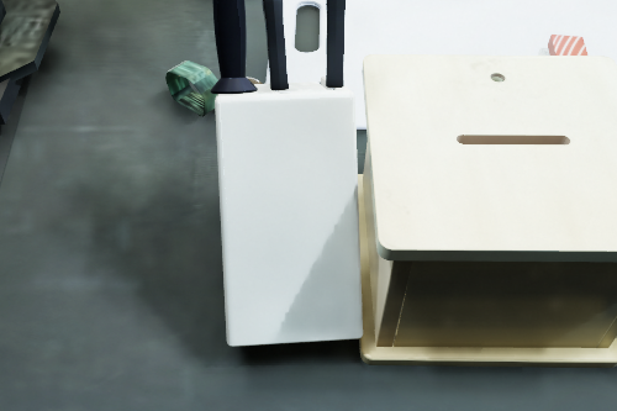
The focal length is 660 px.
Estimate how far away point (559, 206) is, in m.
0.319
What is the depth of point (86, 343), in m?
0.392
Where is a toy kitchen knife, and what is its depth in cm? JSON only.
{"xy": [269, 9], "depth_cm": 32.8}
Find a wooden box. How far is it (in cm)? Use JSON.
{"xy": [542, 214], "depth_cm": 31.6}
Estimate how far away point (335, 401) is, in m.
0.370
